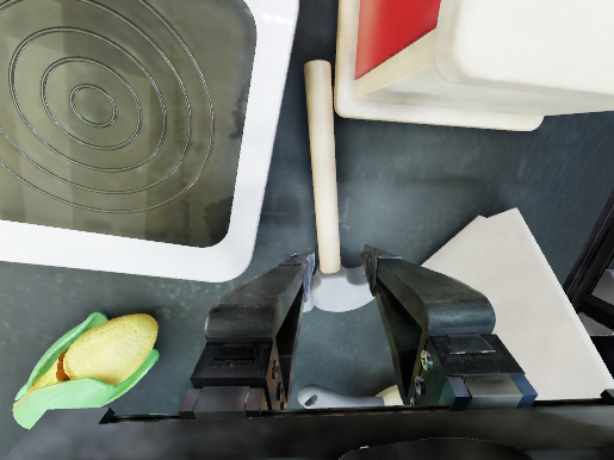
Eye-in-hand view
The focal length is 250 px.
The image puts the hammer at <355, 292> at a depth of 6.6 inches.
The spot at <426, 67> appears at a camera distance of 2.8 inches.
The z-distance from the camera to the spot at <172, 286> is 7.0 inches.
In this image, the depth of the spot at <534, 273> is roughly 5.1 inches.
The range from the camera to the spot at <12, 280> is 6.5 inches.
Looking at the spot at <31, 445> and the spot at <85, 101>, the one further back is the spot at <85, 101>.
